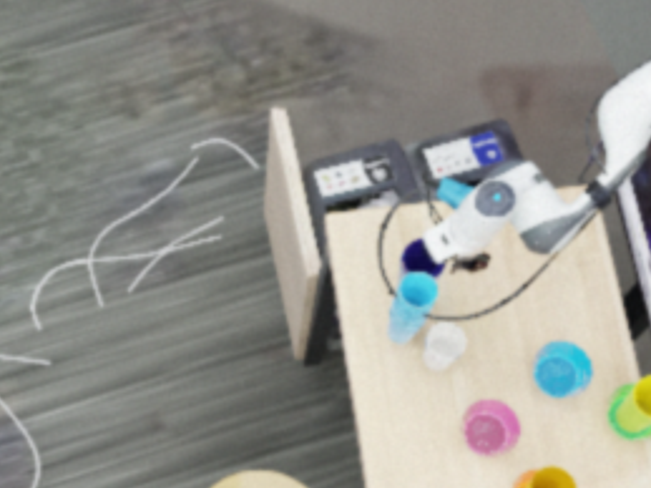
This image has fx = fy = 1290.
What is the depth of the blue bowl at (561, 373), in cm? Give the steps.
Real span: about 11.8 cm
Edges: (532, 369), (592, 369)
Span in pixels = 592 - 532 = 60 px
Distance = focal length * real span / span in pixels = 1290 * 11.8 / 60 = 253.7 cm
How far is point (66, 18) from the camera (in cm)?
408.6
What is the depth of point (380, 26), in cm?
405.3
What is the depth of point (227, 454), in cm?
362.3
